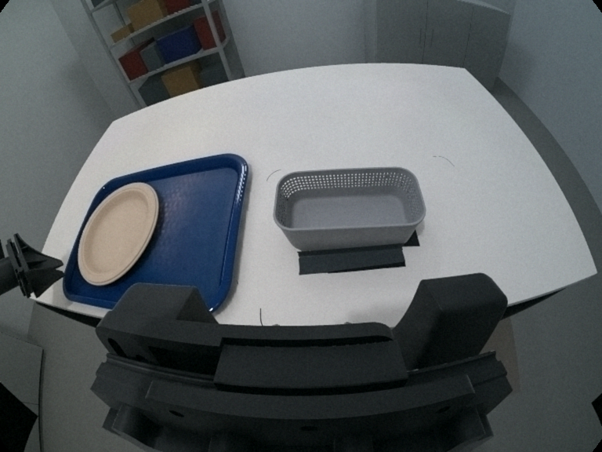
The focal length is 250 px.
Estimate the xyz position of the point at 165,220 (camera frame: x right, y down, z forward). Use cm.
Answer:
(-24.0, -1.0, 40.8)

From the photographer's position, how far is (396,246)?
0.32m

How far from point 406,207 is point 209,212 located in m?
0.31

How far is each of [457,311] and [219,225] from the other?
0.38 meters

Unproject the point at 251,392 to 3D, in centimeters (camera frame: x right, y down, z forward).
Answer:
(-0.8, 2.5, 3.2)

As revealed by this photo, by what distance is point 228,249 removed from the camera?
13.38 inches

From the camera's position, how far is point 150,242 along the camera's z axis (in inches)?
15.24

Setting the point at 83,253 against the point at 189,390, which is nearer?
the point at 189,390

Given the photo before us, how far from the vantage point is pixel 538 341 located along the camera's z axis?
2.384 feet

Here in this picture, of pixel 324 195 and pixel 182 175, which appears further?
pixel 182 175

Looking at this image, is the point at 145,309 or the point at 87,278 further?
the point at 87,278

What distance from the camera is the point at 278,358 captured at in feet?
0.12

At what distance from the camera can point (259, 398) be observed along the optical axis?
28mm

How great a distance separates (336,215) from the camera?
1.192 ft

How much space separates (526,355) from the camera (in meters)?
0.72

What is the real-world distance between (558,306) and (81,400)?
268.0 cm

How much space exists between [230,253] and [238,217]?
0.06m
